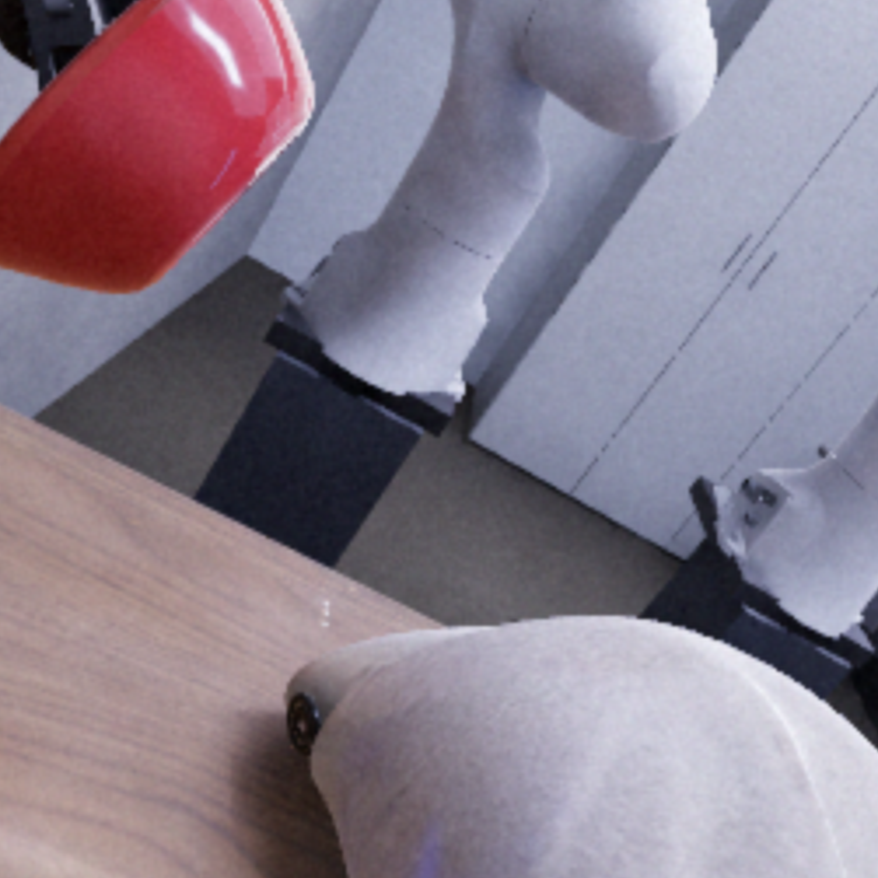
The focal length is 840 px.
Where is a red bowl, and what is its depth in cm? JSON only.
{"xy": [68, 215], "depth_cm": 26.1}
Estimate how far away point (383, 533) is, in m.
2.126
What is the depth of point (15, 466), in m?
0.435
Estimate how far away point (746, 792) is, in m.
0.289
